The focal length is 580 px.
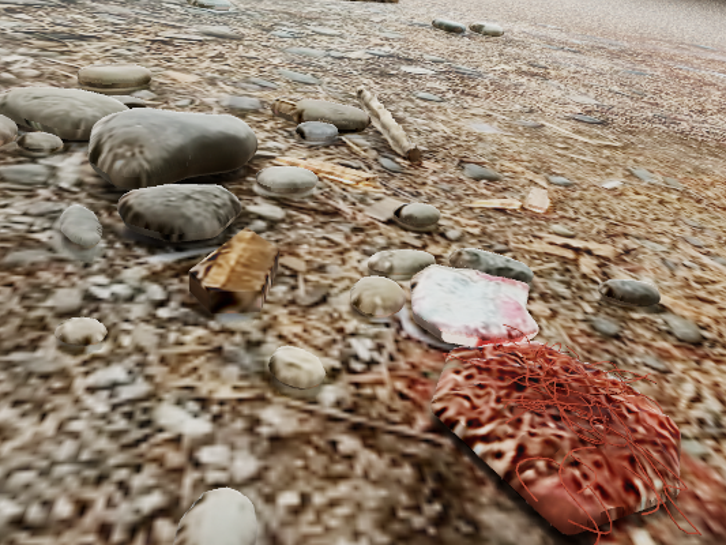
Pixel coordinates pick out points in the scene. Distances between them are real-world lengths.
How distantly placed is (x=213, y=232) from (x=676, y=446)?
0.271m

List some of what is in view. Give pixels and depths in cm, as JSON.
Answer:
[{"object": "pale wood stick", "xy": [387, 124], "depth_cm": 59.9}, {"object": "large grey stone", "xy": [136, 132], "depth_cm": 39.7}]

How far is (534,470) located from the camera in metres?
0.230

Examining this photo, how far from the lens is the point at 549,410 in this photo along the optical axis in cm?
25.6

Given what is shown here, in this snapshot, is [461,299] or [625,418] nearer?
[625,418]

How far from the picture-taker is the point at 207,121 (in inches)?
17.14

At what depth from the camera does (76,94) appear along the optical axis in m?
0.478

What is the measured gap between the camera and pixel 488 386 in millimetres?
263

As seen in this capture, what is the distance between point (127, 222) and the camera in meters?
0.351

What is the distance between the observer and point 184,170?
413 mm

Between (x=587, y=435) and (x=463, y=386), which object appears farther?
(x=463, y=386)

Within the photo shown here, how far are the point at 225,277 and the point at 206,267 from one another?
1.4 cm

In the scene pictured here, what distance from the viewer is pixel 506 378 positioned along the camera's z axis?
271mm

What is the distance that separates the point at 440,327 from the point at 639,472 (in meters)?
0.113

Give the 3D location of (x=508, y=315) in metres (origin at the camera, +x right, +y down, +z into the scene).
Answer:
(0.080, 0.024, 0.319)

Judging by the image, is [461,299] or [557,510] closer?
[557,510]

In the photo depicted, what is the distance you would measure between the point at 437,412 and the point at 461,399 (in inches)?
0.46

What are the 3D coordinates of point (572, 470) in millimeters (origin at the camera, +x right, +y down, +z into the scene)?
(83, 78, 229)
